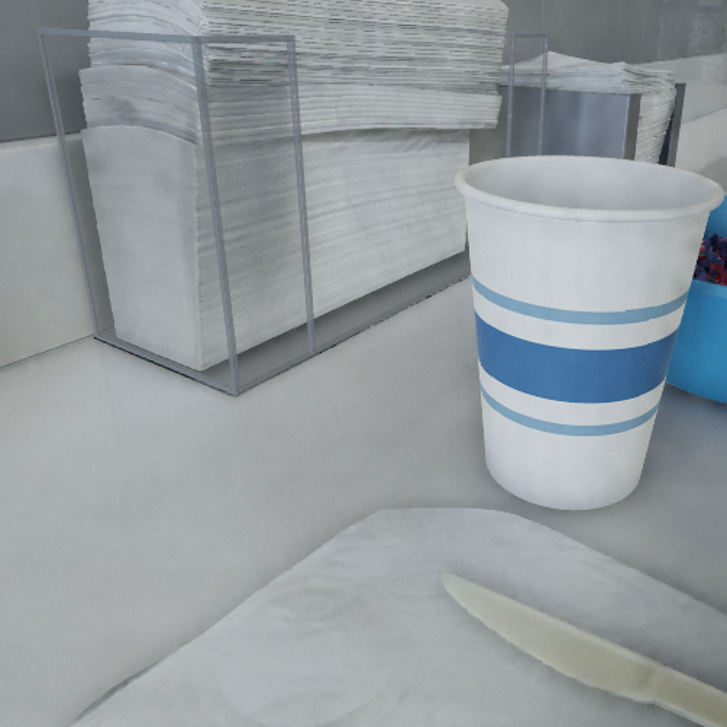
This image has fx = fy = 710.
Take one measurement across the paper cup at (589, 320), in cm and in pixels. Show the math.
Physical size: about 13.4 cm
Opposite edges: (589, 156), (589, 509)
Apparent size = 509 - 156 = 353 px
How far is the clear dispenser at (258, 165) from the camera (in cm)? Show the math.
Physical size: about 15.4 cm
Opposite edges: (234, 35), (296, 364)
Apparent size = sqrt((296 - 234)^2 + (364 - 35)^2) = 335 px
Depth = focal length * physical size / apparent size = 710 * 15.4 / 335 = 32.6 cm
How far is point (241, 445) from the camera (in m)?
0.29
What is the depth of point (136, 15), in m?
0.30
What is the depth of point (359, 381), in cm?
34.2
